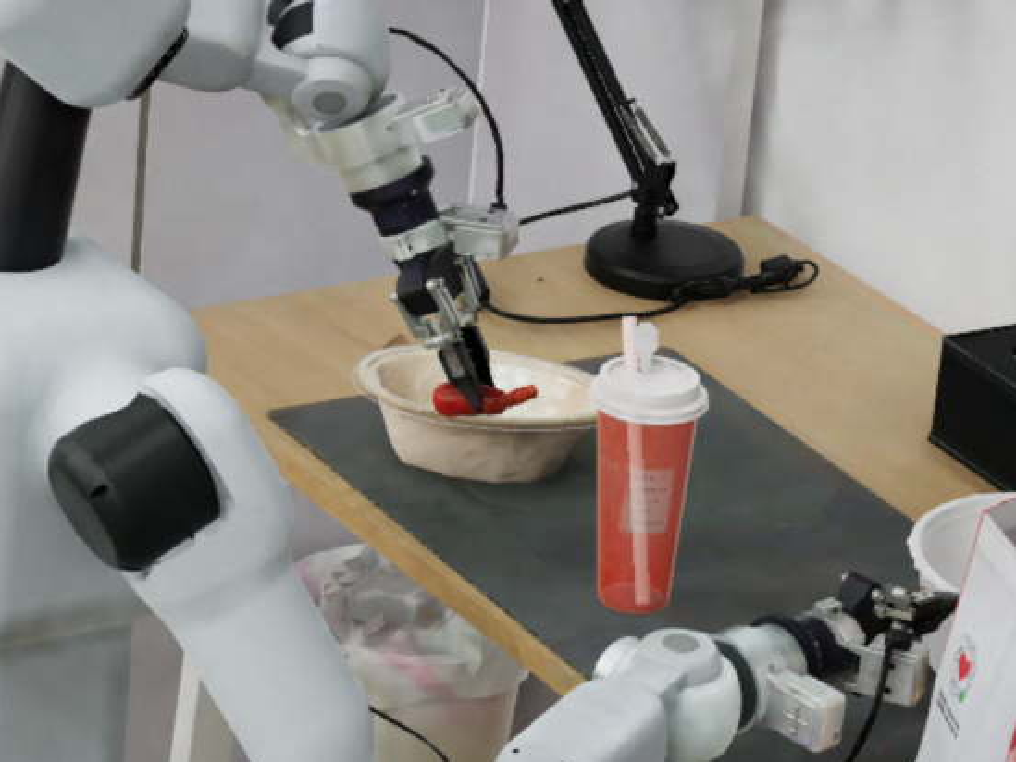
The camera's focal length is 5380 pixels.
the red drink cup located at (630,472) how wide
I'd put it at 6 cm.
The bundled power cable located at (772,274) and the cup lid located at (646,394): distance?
~72 cm
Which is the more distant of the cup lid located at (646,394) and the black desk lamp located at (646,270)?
Probably the black desk lamp.
